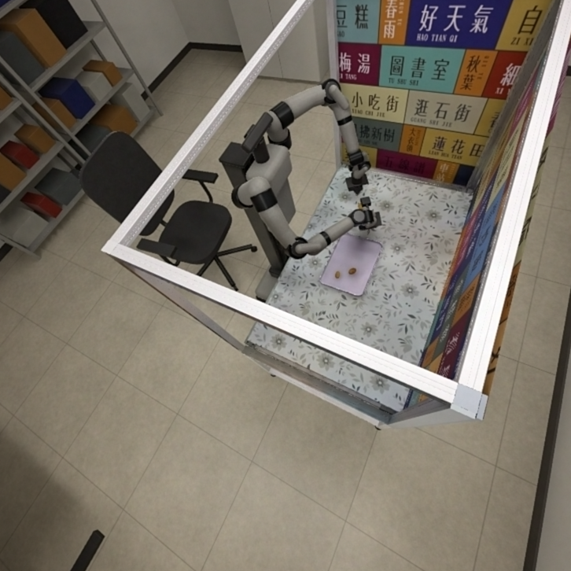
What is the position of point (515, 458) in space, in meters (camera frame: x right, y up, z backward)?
(1.214, -0.915, -1.637)

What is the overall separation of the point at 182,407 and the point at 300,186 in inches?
79.01

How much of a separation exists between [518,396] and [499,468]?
0.406 meters

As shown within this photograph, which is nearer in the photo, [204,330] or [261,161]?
[261,161]

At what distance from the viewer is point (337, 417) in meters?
1.886

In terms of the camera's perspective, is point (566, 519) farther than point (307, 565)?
No

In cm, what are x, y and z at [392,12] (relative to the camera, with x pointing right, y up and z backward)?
(38.4, 98.8, -109.7)

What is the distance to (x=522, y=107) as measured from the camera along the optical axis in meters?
1.026

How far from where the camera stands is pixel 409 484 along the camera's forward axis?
1.677m

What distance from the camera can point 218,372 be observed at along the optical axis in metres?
2.151

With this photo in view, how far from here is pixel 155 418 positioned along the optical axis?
2.100m

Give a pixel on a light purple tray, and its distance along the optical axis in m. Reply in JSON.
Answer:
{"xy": [362, 257], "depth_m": 1.472}

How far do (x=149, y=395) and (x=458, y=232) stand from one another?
7.127 ft

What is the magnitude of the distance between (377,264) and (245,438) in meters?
1.350

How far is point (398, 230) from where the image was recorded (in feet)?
4.930

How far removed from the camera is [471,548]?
1524 mm

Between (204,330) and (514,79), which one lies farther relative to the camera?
(204,330)

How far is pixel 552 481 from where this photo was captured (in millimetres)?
1493
